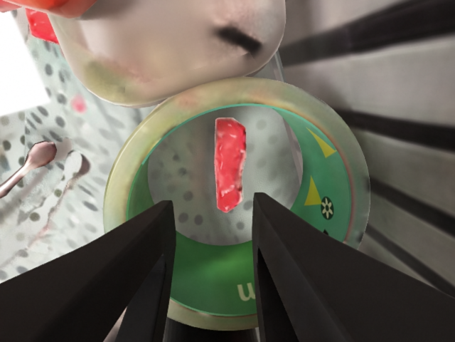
Question: does the gripper need to shift right to line up with the tape roll seen at column 326, row 164
(1) No
(2) Yes
Answer: 2

Question: How much should the end effector move right or left, up or down, and forward or back to get to pixel column 106, row 23?
(1) right: 3 centimeters, then down: 5 centimeters, then forward: 1 centimeter
(2) left: 3 centimeters, then down: 5 centimeters, then forward: 1 centimeter
(3) left: 3 centimeters, then up: 5 centimeters, then forward: 1 centimeter
(4) right: 3 centimeters, then up: 5 centimeters, then forward: 1 centimeter
Answer: 3

Question: What's the distance between the gripper's fingertips and the red wax strip seen at column 230, row 181?
(1) 6 centimeters
(2) 12 centimeters
Answer: 1

Question: Is the tape roll seen at column 326, row 164 still farther away than 2 centimeters along the line the tool tip is pointing?
(1) No
(2) Yes
Answer: 2

Question: Along the gripper's pointing direction, would the wax spatula lie beyond a 2 centimeters advance?
(1) No
(2) Yes
Answer: 2

Question: Depth of pixel column 370, row 165 from the viewer?
(1) 7 centimeters
(2) 19 centimeters
(3) 32 centimeters
(4) 12 centimeters
Answer: 4

